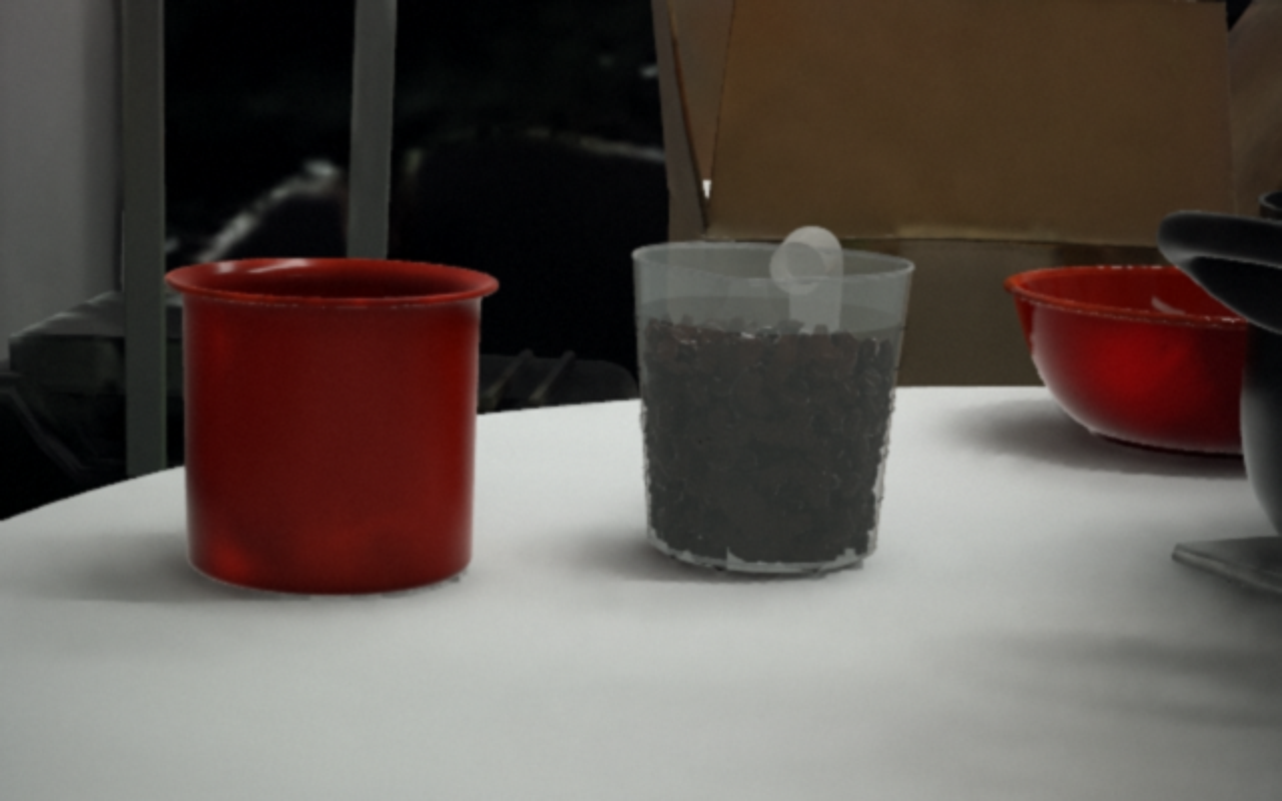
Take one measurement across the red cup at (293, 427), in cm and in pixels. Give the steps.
True size ≈ 7.8 cm
Opposite edges: (184, 427), (476, 427)
Apparent size = 476 - 184 = 292 px
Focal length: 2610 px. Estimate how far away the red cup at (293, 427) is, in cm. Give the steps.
Distance = focal length * true size / apparent size = 2610 * 7.8 / 292 = 69.7 cm
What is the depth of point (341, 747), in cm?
56.2
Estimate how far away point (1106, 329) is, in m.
0.915
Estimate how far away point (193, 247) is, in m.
2.147
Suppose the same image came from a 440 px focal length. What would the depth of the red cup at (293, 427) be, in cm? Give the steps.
Distance = focal length * true size / apparent size = 440 * 7.8 / 292 = 11.8 cm
